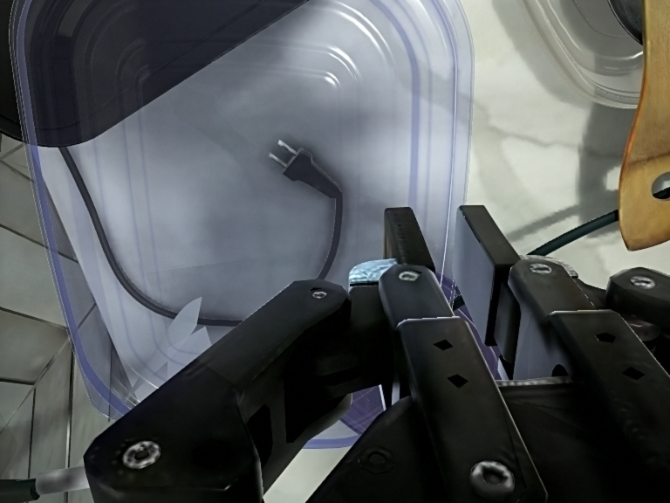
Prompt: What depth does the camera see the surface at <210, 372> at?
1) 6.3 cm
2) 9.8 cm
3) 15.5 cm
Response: 2)

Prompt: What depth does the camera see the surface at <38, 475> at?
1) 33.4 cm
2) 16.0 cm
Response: 1)

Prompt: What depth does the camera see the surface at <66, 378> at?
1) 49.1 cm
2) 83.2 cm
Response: 1)

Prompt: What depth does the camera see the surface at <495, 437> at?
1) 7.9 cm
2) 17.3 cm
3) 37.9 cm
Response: 1)

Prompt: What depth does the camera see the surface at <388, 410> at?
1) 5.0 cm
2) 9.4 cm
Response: 2)

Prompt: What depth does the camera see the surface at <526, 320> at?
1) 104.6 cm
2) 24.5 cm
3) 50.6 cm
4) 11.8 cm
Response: 4)

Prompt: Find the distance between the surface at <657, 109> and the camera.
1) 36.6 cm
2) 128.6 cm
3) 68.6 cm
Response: 1)

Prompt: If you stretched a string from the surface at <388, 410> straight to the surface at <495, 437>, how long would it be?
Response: 2.0 cm

